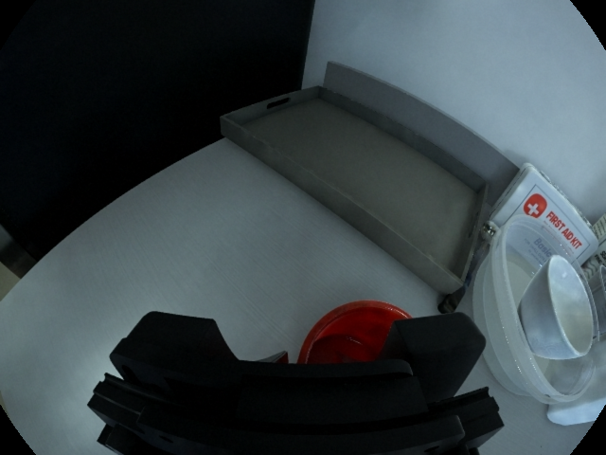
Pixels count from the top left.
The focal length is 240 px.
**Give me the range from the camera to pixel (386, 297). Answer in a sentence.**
The distance from the camera to pixel (386, 297) is 0.238 metres.

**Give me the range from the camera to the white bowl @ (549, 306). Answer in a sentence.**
The distance from the camera to the white bowl @ (549, 306) is 0.141 metres.

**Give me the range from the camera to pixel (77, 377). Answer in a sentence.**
The distance from the camera to pixel (77, 377) is 0.130 metres.

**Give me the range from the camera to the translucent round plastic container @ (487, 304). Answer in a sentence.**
The distance from the camera to the translucent round plastic container @ (487, 304) is 0.200 metres.

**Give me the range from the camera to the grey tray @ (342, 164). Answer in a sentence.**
The distance from the camera to the grey tray @ (342, 164) is 0.354 metres.

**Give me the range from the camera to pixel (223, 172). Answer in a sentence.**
The distance from the camera to pixel (223, 172) is 0.320 metres.

